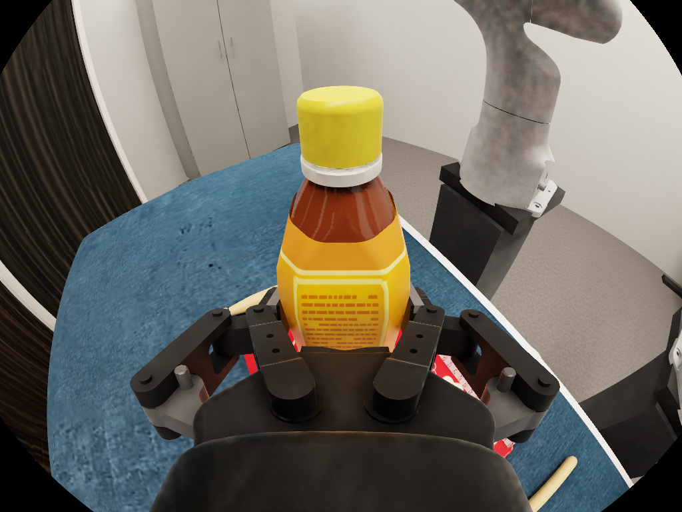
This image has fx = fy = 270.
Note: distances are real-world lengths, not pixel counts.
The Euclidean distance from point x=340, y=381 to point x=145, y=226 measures 511 mm.
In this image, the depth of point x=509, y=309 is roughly 1028 mm.
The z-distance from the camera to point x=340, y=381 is 72 mm.
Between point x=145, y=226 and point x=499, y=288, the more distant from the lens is point x=499, y=288.
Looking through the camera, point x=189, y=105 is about 1382 mm away.
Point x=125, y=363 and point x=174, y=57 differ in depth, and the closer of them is point x=125, y=363.
